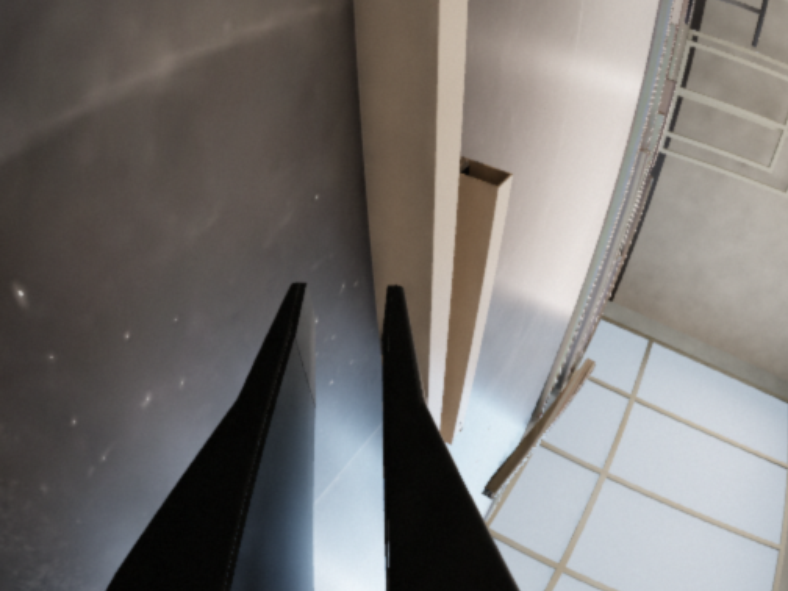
(1) The spot at pixel (346,82) is on the left or the right of the end effector?
Solution: Left
(2) Along the tool's pointing axis, how far past the tip is the spot at pixel (332,77)? (in inches)
Solution: 3.9 in
(3) Which side would I find the spot at pixel (332,77) on relative to my fingers, left or right?
Solution: Left
(4) Report the distance the spot at pixel (346,82) lies ahead of the fingertips along the gripper's heading. (in inches)
Solution: 4.1 in
